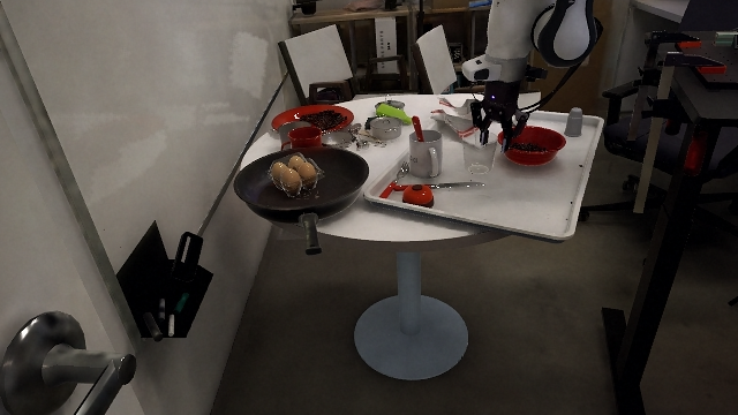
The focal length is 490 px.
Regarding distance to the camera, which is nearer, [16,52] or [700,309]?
[16,52]

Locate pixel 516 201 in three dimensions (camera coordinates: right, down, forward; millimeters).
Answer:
(321, -14, 1062)

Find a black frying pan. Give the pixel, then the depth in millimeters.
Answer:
[349,183], 1179 millimeters

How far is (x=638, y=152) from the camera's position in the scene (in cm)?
198.1

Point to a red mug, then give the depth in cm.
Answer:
[313, 140], 125.2 cm

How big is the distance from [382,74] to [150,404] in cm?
216.3

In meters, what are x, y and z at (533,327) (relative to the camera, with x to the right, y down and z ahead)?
(0.581, 0.426, 1.720)

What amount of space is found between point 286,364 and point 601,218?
1.582 meters

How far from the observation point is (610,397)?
1.462 meters

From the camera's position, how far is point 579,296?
1.840m

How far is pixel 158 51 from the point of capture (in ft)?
3.799

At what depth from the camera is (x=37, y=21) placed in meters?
0.751

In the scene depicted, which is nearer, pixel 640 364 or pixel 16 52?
pixel 16 52

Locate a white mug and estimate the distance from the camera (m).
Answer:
[421,158], 1.152 m

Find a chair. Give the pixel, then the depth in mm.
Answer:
[431, 43], 2462 mm

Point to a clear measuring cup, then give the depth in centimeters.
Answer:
(479,153), 113.7 centimeters

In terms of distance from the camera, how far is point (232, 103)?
1709mm

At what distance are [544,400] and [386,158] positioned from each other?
2.875 ft

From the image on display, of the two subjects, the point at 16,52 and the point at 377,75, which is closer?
the point at 16,52

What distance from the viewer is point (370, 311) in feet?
5.971

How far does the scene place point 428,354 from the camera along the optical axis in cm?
161.8

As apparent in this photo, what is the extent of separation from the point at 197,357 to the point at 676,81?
1288 mm
